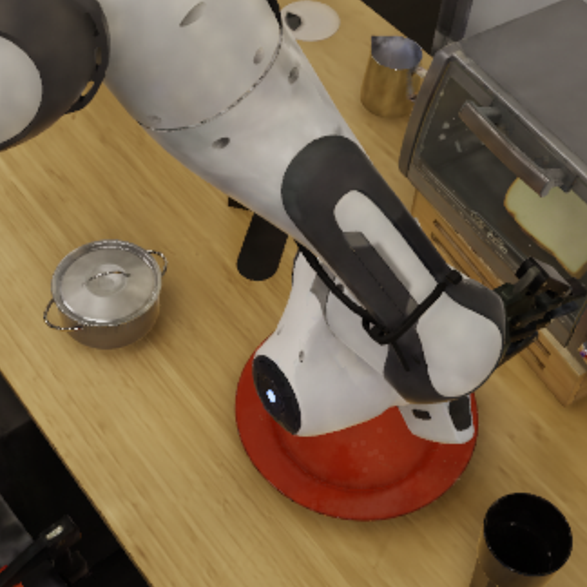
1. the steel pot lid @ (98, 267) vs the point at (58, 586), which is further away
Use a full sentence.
Comparing how far the steel pot lid @ (98, 267) and the point at (58, 586) are from the camera, the farther is the steel pot lid @ (98, 267).
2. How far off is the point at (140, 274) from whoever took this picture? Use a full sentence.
Relative to the camera, the point at (140, 274) sits at a depth of 1.176 m.
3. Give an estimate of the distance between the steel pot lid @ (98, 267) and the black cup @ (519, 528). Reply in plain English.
Straight-line distance, the steel pot lid @ (98, 267) to the black cup @ (519, 528): 0.525 m.
